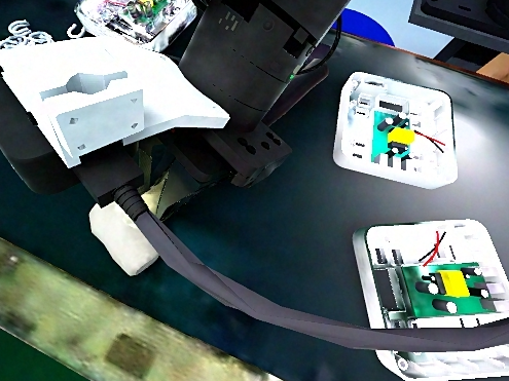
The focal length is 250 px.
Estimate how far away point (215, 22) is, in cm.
11.0
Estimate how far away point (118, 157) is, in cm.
8.5
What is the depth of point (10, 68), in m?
0.08
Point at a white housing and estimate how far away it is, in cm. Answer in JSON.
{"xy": [458, 290], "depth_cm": 17.3}
